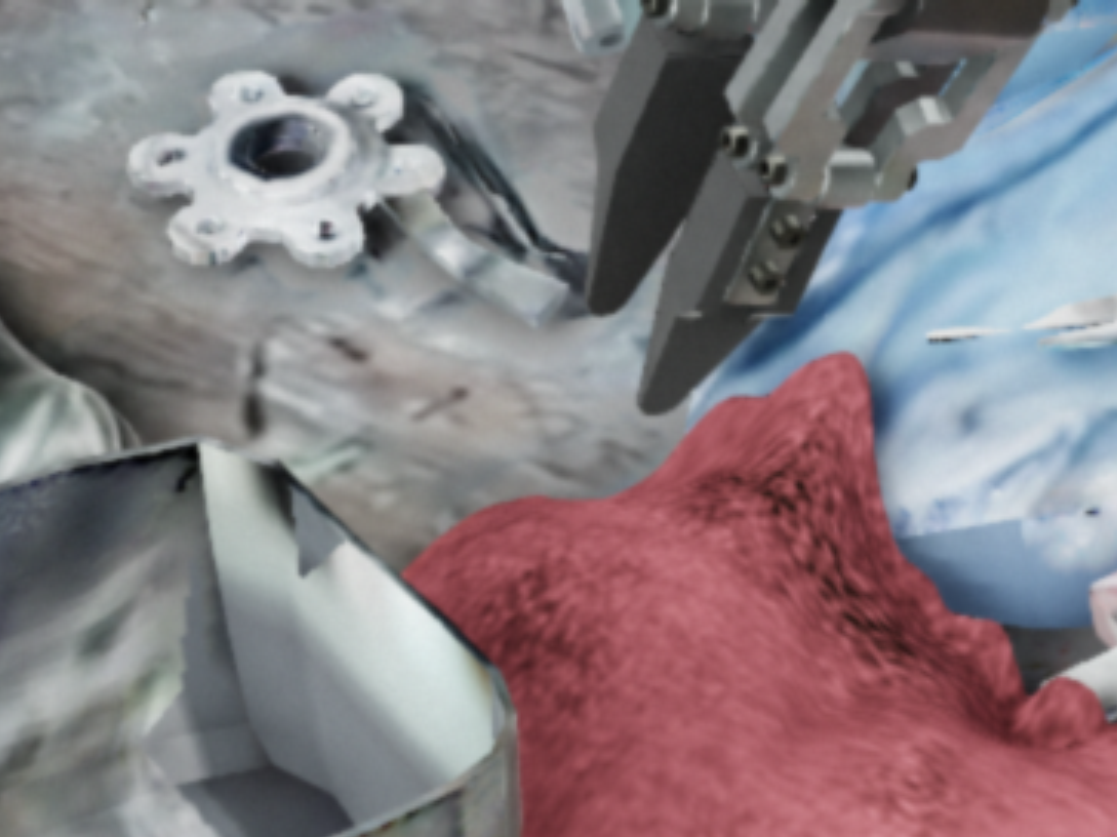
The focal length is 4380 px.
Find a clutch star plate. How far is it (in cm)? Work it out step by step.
Location: (330, 140)
Endpoints: (126, 165), (445, 173)
Size in pixels = √((445 - 126)² + (173 - 165)²) = 319 px
Real size ≈ 7.5 cm
Depth = focal length × real size / size in pixels = 4380 × 7.5 / 319 = 103.0 cm
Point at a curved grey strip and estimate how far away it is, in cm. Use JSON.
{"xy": [512, 278], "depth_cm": 99.1}
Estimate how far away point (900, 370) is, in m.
0.910
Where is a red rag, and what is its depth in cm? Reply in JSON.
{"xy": [730, 647], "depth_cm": 86.8}
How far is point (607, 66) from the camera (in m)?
1.052
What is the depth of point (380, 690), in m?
0.836
